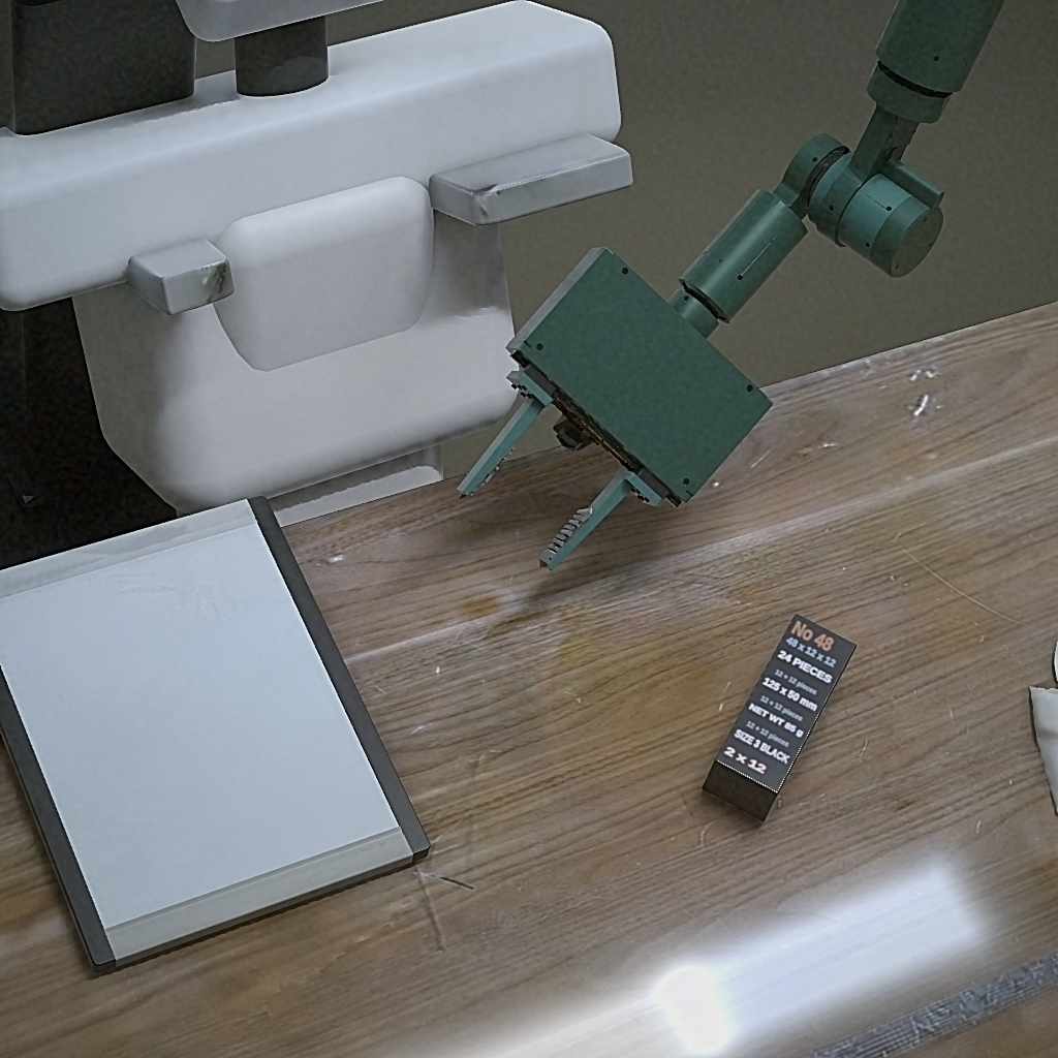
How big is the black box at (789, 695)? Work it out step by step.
Actual span: about 13.5 cm
Edges: (731, 805), (825, 628)
Span in pixels = sqrt((825 - 731)^2 + (805 - 628)^2) = 200 px
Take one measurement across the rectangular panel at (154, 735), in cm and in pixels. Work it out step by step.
Actual span: about 21.8 cm
Edges: (21, 788), (344, 662)
Span in pixels = sqrt((344 - 21)^2 + (788 - 662)^2) = 347 px
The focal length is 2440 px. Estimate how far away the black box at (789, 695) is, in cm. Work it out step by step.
Depth = focal length * actual span / span in pixels = 2440 * 13.5 / 200 = 164.7 cm
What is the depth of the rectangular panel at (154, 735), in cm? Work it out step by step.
Depth = focal length * actual span / span in pixels = 2440 * 21.8 / 347 = 153.3 cm
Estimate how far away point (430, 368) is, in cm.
193.0
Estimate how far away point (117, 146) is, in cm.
175.1
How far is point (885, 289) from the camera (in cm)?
298.5
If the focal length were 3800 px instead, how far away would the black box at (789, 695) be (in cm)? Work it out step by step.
Depth = focal length * actual span / span in pixels = 3800 * 13.5 / 200 = 256.5 cm
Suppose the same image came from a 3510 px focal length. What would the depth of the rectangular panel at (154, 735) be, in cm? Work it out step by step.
Depth = focal length * actual span / span in pixels = 3510 * 21.8 / 347 = 220.5 cm
